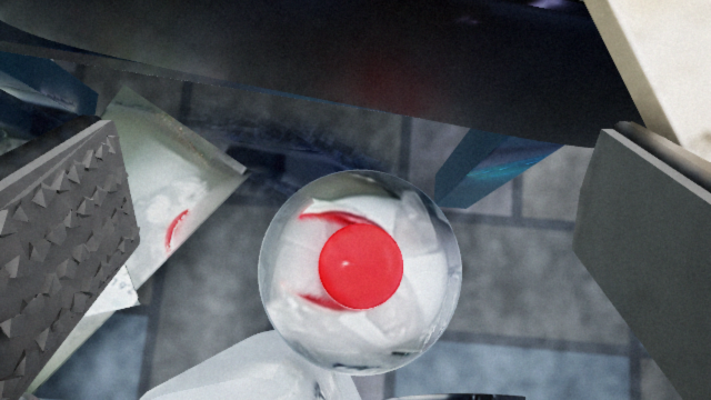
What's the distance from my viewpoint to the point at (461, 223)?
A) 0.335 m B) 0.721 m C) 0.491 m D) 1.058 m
C
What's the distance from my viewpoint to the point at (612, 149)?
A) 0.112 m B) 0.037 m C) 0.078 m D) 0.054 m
C
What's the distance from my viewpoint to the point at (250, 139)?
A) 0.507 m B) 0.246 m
A
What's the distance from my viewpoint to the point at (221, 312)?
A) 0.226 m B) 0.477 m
B
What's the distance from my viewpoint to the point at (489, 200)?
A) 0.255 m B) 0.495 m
B
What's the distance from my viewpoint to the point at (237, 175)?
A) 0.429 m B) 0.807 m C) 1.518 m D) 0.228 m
A
